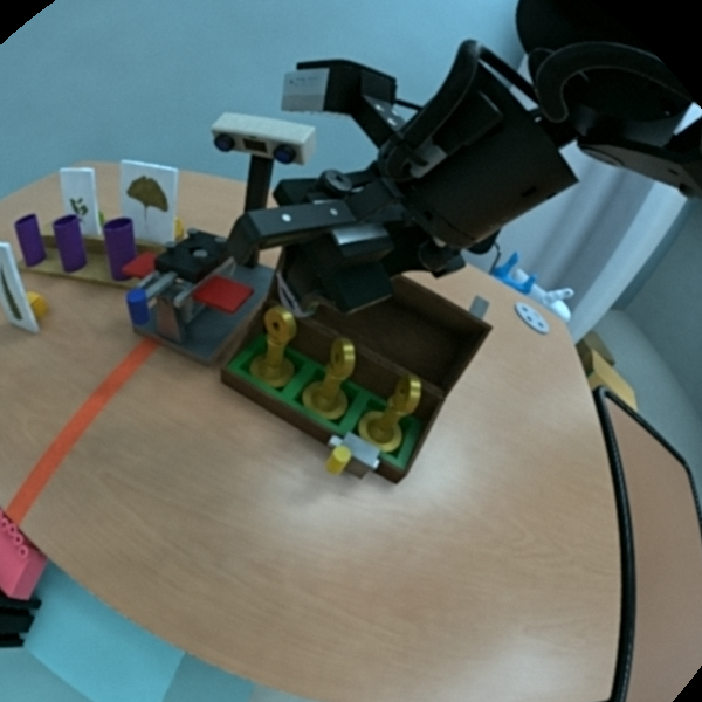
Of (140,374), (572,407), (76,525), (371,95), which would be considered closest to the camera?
(371,95)

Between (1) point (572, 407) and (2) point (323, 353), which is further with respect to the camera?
(1) point (572, 407)

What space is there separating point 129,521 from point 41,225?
0.59 meters

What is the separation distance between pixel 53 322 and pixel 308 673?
0.41m

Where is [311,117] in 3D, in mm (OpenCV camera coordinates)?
(-122, -874, 989)

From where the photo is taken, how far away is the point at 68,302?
0.903 feet

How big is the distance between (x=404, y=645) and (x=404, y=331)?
261 millimetres

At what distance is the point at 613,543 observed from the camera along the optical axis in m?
0.26

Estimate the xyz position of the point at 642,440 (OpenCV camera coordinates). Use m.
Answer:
(0.592, 0.153, 0.448)

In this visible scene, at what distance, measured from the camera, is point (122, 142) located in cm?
74.0

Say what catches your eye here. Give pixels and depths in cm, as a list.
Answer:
- white leaf card [18, 312]: 21.5 cm
- machine [212, 289]: 25.2 cm

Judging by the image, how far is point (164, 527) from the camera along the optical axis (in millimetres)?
171

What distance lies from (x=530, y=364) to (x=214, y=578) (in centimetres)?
48.5

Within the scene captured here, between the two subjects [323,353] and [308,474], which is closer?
[308,474]

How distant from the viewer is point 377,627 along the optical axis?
0.538 feet

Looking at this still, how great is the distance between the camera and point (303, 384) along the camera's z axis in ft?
0.88

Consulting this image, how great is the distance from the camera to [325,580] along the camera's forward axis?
18.1cm

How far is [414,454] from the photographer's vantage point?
24.2 cm
